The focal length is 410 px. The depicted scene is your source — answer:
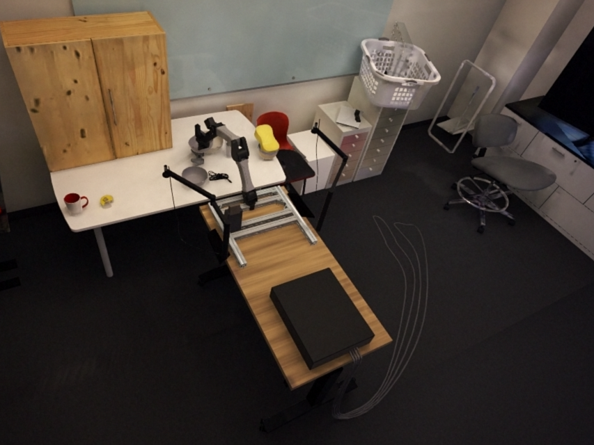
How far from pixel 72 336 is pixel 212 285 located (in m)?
0.970

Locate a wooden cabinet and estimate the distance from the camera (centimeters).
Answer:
(63,74), 216.5 centimeters

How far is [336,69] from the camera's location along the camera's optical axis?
3.662 meters

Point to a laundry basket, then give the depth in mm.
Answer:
(385, 87), 3262 mm

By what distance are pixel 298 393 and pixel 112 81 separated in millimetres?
2213

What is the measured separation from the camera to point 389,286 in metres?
3.332

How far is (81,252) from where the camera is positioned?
3.016 m

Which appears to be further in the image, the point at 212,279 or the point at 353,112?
the point at 353,112

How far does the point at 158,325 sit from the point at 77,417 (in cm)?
69.7

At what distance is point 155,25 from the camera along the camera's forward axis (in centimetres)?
234.1

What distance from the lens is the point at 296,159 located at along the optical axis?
136.08 inches

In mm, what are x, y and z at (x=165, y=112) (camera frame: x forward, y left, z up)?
(2661, 866, 727)

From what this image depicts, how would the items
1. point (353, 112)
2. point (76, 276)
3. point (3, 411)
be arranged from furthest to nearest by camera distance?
1. point (353, 112)
2. point (76, 276)
3. point (3, 411)

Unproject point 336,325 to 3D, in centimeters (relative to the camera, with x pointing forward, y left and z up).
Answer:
(203.9, -19.5, -50.9)

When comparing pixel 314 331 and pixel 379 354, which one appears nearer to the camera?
pixel 314 331

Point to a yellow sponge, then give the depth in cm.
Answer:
(266, 143), 291.2 cm

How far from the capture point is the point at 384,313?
315.0 cm

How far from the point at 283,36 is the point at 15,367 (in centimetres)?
289.8

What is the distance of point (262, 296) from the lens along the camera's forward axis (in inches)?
85.61

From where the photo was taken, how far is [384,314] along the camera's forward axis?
3145 mm
